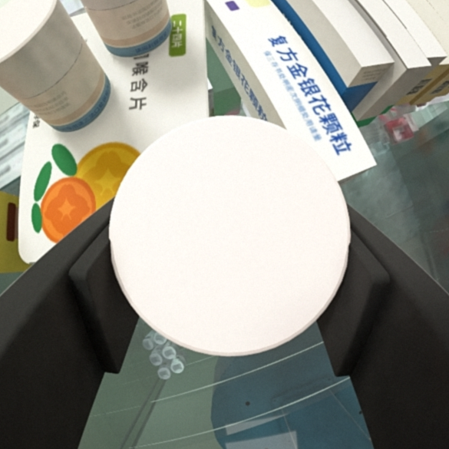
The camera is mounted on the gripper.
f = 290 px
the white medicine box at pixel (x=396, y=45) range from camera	98 millimetres
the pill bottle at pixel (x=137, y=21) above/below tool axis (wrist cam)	77 millimetres up
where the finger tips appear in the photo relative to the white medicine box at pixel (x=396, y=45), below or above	below
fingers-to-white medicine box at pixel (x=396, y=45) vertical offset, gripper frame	70 millimetres up
